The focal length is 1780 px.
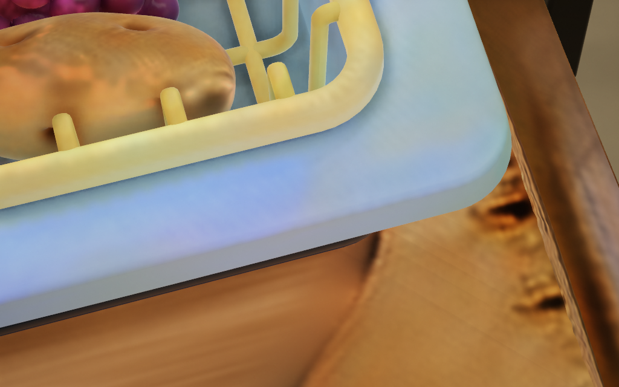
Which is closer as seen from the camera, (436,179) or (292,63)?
(436,179)

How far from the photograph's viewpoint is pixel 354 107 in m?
0.401

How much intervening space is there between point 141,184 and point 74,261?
2.3cm

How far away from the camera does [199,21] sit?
0.480 m

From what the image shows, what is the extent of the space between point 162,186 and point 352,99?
0.047m

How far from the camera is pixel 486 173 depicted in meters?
0.401

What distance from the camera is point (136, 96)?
0.409m

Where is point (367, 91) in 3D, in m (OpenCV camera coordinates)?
(0.013, -0.023, 0.401)

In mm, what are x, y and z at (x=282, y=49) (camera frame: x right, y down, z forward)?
(-7, -38, 466)

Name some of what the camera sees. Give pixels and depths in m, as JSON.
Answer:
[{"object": "yellow dish rack", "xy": [343, 97], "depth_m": 0.399}]

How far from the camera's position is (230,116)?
397mm

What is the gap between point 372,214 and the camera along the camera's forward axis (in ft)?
1.309

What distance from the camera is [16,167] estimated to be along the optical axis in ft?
1.288

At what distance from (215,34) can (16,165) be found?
0.101 meters

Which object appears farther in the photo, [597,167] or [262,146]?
[597,167]

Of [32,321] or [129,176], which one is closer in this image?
[129,176]

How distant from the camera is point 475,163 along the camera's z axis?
0.400 metres

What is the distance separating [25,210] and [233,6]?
0.102 metres
